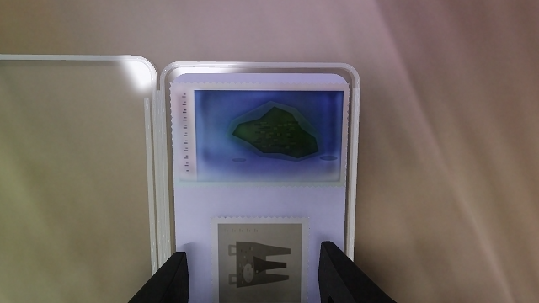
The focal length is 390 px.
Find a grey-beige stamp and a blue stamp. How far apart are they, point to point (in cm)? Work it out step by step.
Grey-beige stamp: at (278, 267), depth ≈ 12.0 cm
Blue stamp: at (223, 138), depth ≈ 11.4 cm
Gap in the image plane ≈ 4.2 cm
Depth gap = 12.0 - 11.4 = 0.6 cm
Distance = √(gap in the image plane² + depth gap²) = √(4.2² + 0.6²) = 4.2 cm
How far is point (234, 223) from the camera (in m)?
0.12
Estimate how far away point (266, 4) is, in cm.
11.5
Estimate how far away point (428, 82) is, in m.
0.12
